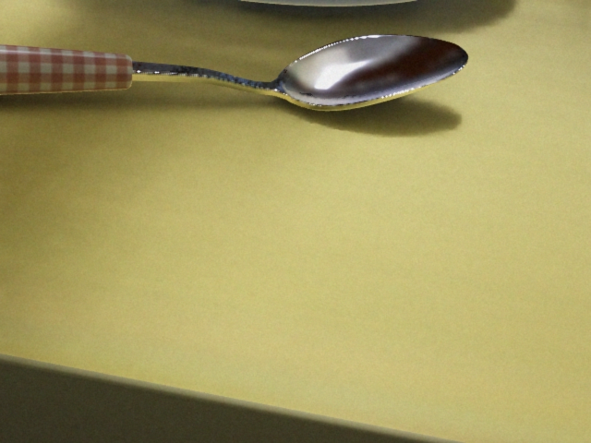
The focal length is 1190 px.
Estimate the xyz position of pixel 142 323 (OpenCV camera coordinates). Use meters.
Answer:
(-0.028, 0.018, 0.215)

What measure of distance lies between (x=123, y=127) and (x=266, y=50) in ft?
0.28

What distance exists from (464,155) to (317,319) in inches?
3.96

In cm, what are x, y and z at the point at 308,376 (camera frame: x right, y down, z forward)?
(0.2, 2.7, 20.6)

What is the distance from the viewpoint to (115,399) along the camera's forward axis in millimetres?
200

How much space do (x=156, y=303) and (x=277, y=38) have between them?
0.18 meters

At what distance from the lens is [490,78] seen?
1.215 ft

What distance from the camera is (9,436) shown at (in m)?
0.21

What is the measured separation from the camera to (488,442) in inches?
7.64

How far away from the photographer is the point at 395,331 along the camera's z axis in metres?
0.22

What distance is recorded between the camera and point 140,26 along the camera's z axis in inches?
14.89

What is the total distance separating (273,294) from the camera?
0.23 m

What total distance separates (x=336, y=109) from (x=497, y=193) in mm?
53

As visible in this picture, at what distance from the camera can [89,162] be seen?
0.909 ft

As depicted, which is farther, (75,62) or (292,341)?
(75,62)

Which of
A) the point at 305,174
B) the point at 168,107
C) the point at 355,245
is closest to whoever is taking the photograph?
the point at 355,245

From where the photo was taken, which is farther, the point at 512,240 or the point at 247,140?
the point at 247,140
